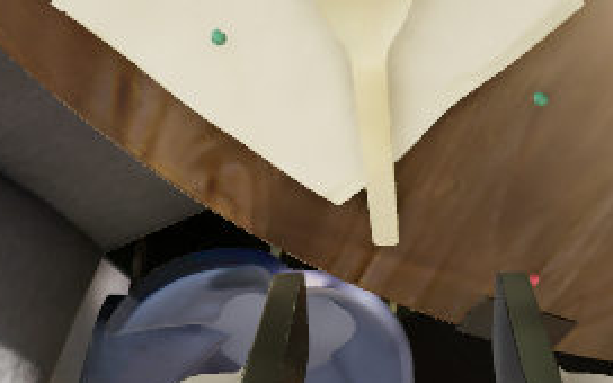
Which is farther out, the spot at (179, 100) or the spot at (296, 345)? The spot at (179, 100).
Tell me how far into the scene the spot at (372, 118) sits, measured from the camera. 0.224 m.
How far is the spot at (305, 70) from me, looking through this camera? 0.223 m.
